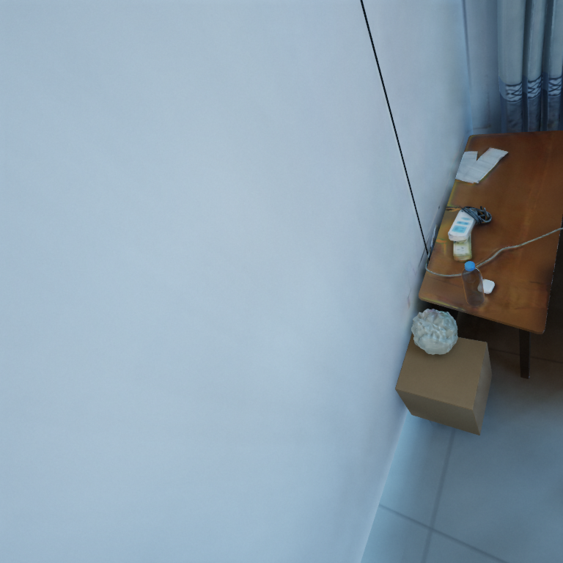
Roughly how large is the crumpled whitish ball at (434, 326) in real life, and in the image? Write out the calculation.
Actual size ≈ 17.3 cm
Edge pixels: (434, 309), (434, 354)
Size in the image = 354 - 309 = 45 px
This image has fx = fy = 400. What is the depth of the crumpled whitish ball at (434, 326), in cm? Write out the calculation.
Depth = focal length * actual size / size in the image = 400 * 17.3 / 45 = 153.8 cm
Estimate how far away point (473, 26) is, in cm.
167.0
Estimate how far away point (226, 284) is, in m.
0.732
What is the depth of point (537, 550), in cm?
137.5
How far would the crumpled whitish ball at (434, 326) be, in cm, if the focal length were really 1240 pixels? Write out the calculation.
Depth = focal length * actual size / size in the image = 1240 * 17.3 / 45 = 476.7 cm
